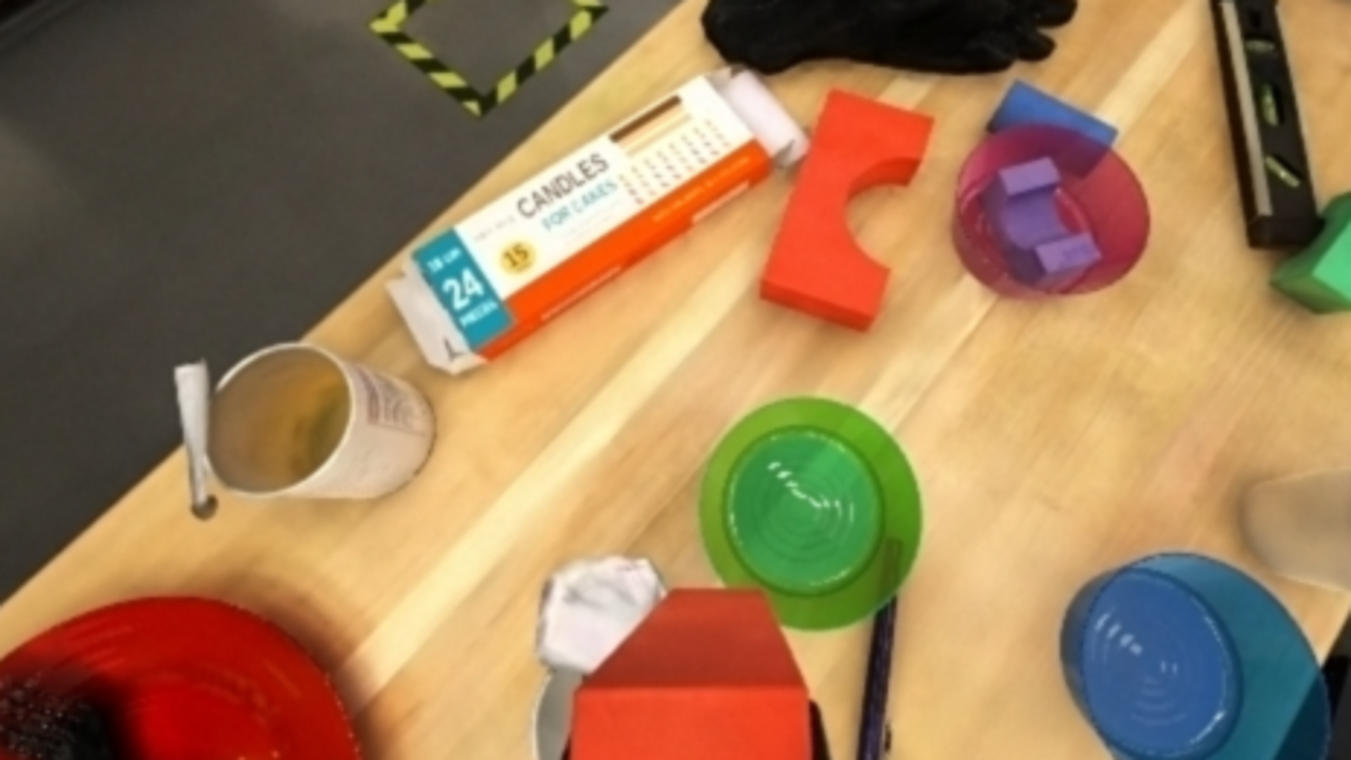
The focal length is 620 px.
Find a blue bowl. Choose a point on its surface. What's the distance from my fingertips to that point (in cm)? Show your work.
Where the fingertips would meet: at (701, 745), depth: about 11.5 cm
Blue bowl: at (1244, 694), depth: about 33.8 cm
Ahead = object depth - fingertip depth = 33.8 - 11.5 = 22.3 cm
Right of the fingertips: about 28.6 cm
Down from the fingertips: about 13.0 cm
Distance = sqrt(ahead^2 + right^2 + down^2) = sqrt(22.3^2 + 28.6^2 + 13.0^2) = 38.5 cm
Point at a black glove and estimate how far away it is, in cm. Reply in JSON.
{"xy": [956, 24], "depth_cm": 42.6}
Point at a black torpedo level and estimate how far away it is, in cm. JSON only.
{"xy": [1235, 27], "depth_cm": 46.6}
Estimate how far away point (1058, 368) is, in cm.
40.2
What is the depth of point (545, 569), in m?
0.366
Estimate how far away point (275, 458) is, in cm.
34.8
